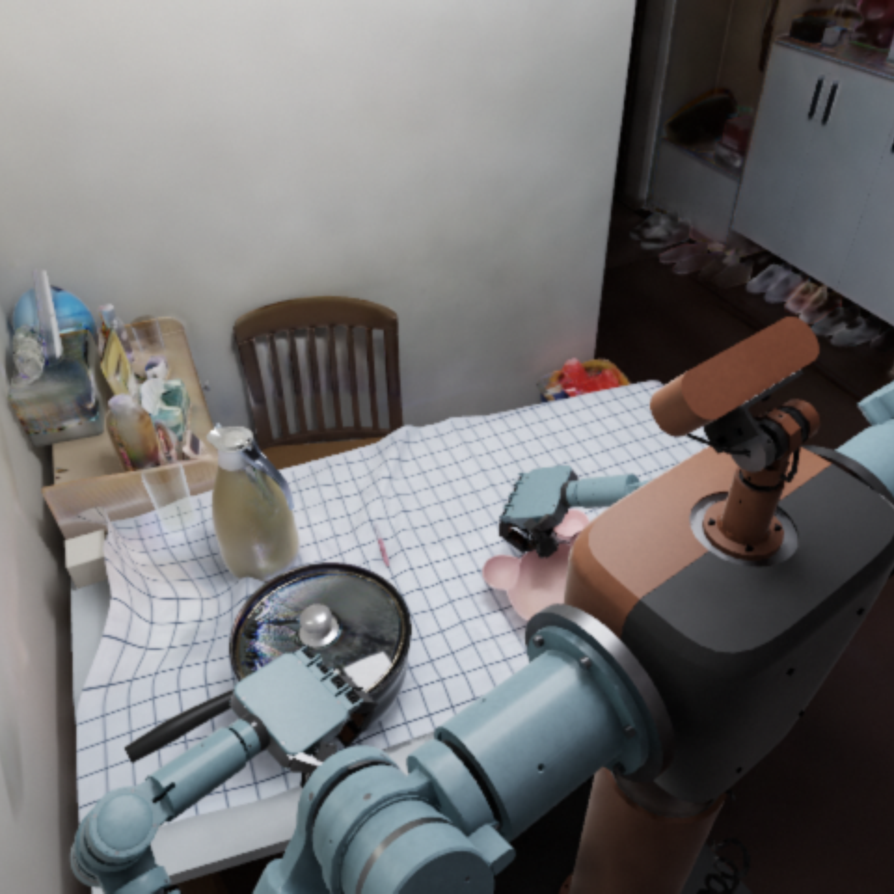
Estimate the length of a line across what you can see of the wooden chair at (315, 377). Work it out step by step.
True size ≈ 42.9 cm
Endpoints: (247, 393), (398, 359)
Size in the image = √((398 - 247)² + (393 - 359)²) = 155 px
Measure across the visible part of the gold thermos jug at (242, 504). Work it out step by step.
True size ≈ 14.2 cm
Endpoints: (212, 509), (292, 496)
Size in the image = √((292 - 212)² + (509 - 496)²) = 81 px
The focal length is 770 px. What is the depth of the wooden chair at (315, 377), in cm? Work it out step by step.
Distance from the camera = focal length · true size / size in the image = 770 · 42.9 / 155 = 213.1 cm
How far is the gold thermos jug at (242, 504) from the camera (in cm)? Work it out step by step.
Distance from the camera = focal length · true size / size in the image = 770 · 14.2 / 81 = 135.0 cm
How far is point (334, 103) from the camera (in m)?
1.792
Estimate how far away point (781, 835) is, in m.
1.696
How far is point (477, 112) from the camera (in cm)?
193.6
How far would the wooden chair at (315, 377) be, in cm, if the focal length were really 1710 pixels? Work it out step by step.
Distance from the camera = focal length · true size / size in the image = 1710 · 42.9 / 155 = 473.3 cm
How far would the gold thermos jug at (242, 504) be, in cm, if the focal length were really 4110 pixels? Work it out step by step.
Distance from the camera = focal length · true size / size in the image = 4110 · 14.2 / 81 = 720.5 cm
